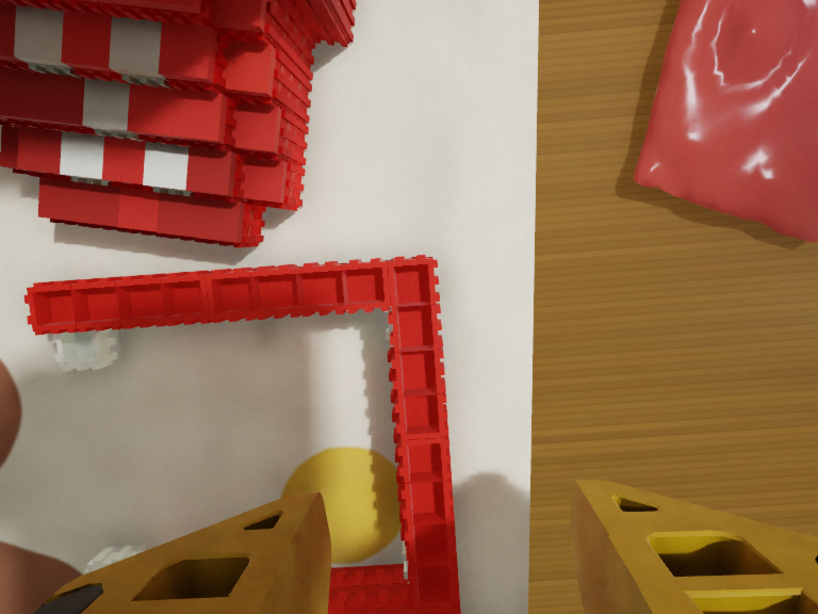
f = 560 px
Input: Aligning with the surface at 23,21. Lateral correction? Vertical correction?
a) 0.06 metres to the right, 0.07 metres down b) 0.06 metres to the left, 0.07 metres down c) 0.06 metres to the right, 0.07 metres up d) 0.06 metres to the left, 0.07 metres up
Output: d) 0.06 metres to the left, 0.07 metres up
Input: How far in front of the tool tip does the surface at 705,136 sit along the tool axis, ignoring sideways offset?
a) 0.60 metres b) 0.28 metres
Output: b) 0.28 metres
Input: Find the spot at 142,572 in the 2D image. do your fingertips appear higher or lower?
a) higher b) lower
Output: a) higher
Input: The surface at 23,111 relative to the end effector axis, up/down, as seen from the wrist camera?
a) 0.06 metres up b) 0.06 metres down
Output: a) 0.06 metres up
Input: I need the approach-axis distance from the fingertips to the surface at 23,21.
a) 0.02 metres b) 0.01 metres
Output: a) 0.02 metres
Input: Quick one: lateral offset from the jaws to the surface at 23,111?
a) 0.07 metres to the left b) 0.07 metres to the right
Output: a) 0.07 metres to the left
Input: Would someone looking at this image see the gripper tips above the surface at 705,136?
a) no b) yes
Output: a) no
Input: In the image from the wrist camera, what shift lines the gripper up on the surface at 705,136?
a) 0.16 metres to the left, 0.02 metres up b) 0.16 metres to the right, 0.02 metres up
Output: b) 0.16 metres to the right, 0.02 metres up
